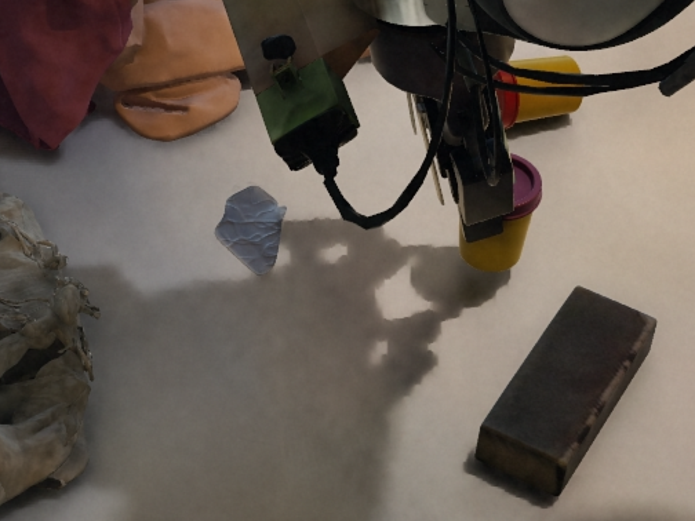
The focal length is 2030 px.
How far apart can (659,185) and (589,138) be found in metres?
0.057

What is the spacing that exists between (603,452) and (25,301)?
0.316 metres

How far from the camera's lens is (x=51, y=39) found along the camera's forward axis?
3.865 feet

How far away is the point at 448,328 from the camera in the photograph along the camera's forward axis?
1.140 meters

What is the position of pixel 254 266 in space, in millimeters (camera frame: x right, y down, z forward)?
(-53, 4, 1163)

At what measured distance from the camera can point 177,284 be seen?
1149 mm

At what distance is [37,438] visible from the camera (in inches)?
40.25

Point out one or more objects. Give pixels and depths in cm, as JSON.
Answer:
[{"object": "black eraser block", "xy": [560, 396], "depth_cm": 107.2}]

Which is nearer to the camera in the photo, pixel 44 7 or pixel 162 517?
pixel 162 517

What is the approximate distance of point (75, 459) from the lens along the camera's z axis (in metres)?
1.040

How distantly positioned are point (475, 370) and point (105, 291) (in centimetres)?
21.2

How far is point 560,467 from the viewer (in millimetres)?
1041

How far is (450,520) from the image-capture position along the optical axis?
3.422 ft

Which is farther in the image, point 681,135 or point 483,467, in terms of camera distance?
point 681,135

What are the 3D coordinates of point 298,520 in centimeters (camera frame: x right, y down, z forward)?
(-2.5, 13.3, 103.6)

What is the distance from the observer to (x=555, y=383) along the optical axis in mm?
1078

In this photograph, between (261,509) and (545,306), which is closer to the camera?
(261,509)

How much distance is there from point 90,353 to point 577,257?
0.302 m
